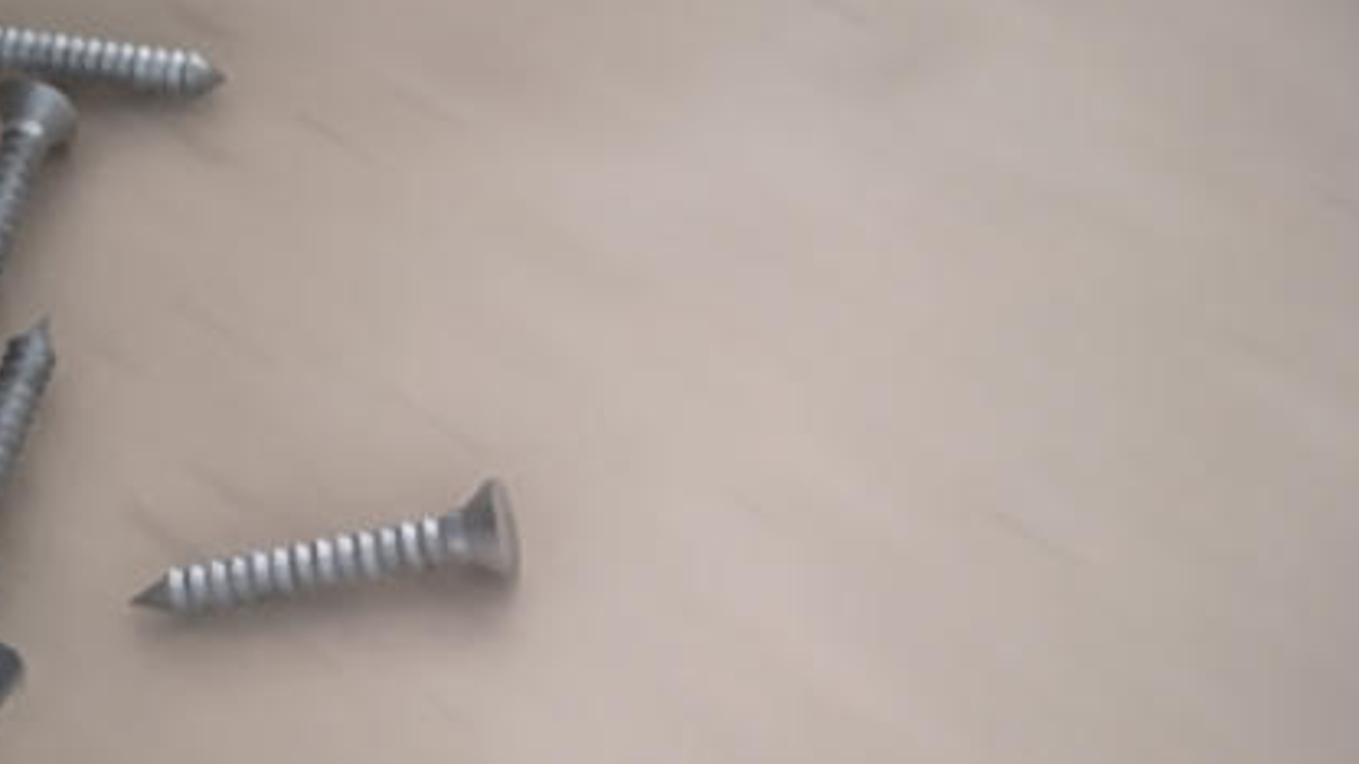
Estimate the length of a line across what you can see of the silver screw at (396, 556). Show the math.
True span ~ 2.6 cm
Endpoints: (178, 617), (515, 524)
Apparent span = sqrt((515 - 178)**2 + (617 - 524)**2) = 350 px
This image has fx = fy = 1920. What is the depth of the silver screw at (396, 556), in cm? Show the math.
Depth = focal length * true span / apparent span = 1920 * 2.6 / 350 = 14.3 cm
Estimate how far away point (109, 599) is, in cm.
14.4
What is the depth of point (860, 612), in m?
0.135
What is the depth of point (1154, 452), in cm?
13.9
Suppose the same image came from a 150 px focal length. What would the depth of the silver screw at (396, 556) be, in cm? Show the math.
Depth = focal length * true span / apparent span = 150 * 2.6 / 350 = 1.1 cm
